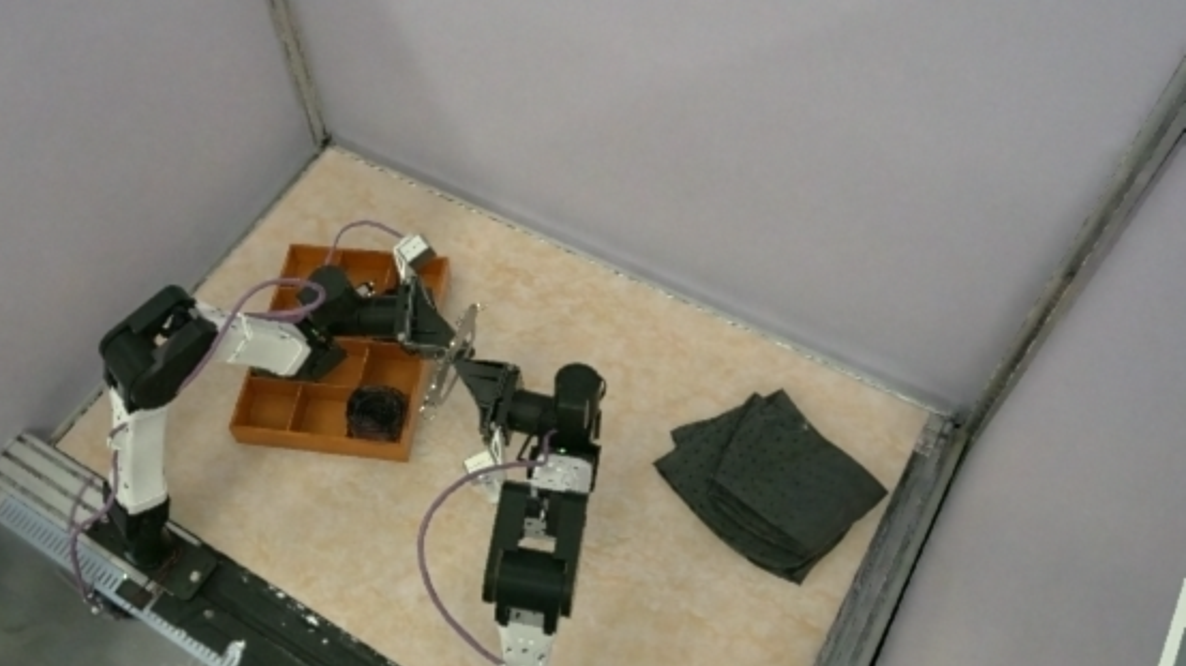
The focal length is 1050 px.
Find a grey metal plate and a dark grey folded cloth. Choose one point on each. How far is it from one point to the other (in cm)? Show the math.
Grey metal plate: pixel (439, 375), depth ≈ 132.9 cm
Dark grey folded cloth: pixel (761, 515), depth ≈ 140.2 cm
Offset across the image ≈ 46.3 cm
Depth offset = 140.2 - 132.9 = 7.3 cm
Total distance = √(offset across the image² + depth offset²) = √(46.3² + 7.3²) = 46.9 cm
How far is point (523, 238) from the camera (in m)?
1.767
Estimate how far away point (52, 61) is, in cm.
139.8
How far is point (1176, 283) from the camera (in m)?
0.764
